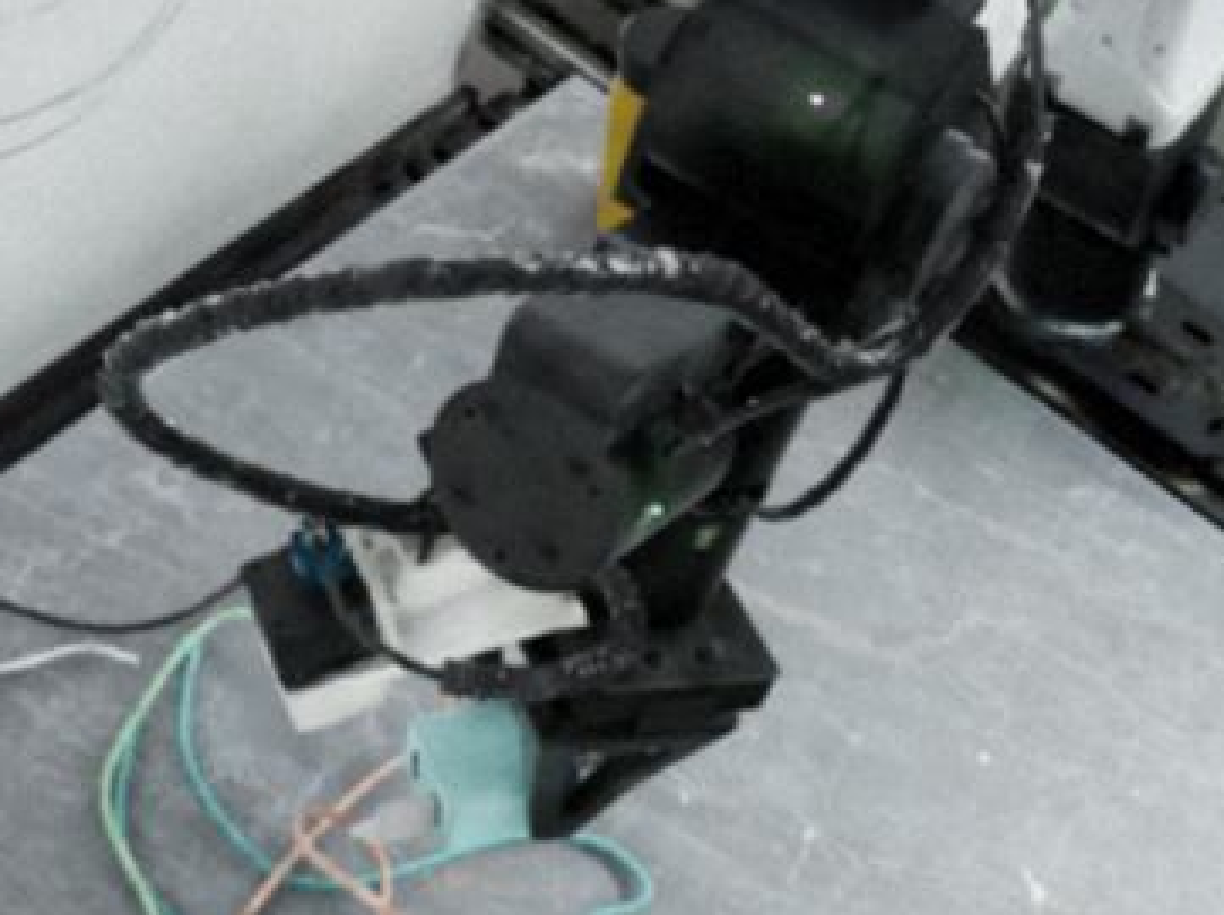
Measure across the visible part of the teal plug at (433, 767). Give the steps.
Real span: about 4.1 cm
Edges: (429, 715), (439, 843)
Apparent span = sqrt((439 - 429)^2 + (843 - 715)^2) = 128 px
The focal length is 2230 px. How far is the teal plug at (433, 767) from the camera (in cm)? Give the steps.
Depth = focal length * real span / apparent span = 2230 * 4.1 / 128 = 71.4 cm
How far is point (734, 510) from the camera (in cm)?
62.8
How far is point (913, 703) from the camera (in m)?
0.864
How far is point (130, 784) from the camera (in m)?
0.816
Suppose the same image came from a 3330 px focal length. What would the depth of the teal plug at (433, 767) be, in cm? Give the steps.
Depth = focal length * real span / apparent span = 3330 * 4.1 / 128 = 106.7 cm
